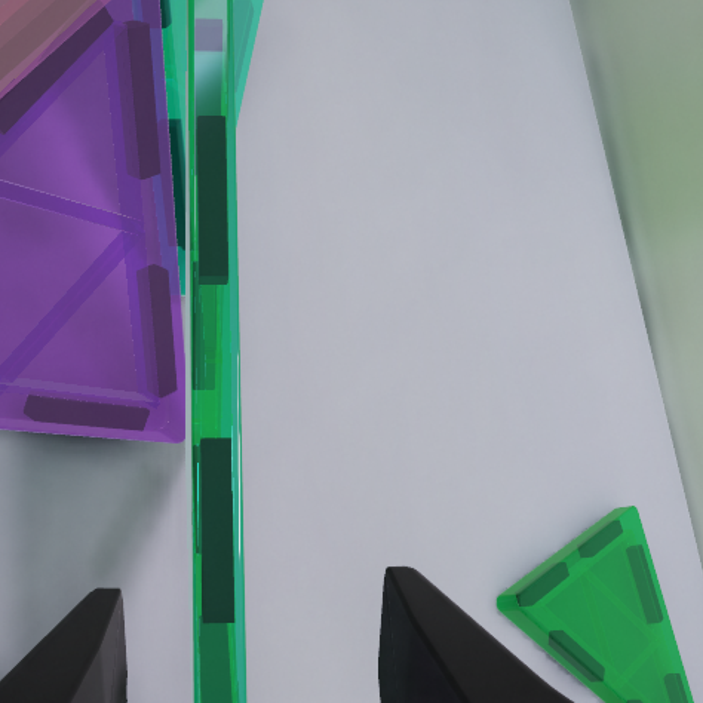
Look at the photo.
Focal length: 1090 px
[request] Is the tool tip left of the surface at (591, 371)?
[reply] Yes.
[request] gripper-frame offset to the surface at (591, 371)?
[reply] Right by 0.092 m / down by 0.057 m / forward by 0.170 m.
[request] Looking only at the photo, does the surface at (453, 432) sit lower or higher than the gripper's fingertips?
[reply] Higher.
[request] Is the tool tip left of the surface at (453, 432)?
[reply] Yes.
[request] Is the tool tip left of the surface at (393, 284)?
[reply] Yes.
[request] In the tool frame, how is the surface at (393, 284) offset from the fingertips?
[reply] Right by 0.031 m / down by 0.011 m / forward by 0.122 m.
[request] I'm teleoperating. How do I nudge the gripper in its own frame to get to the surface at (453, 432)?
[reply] Right by 0.044 m / down by 0.041 m / forward by 0.112 m.
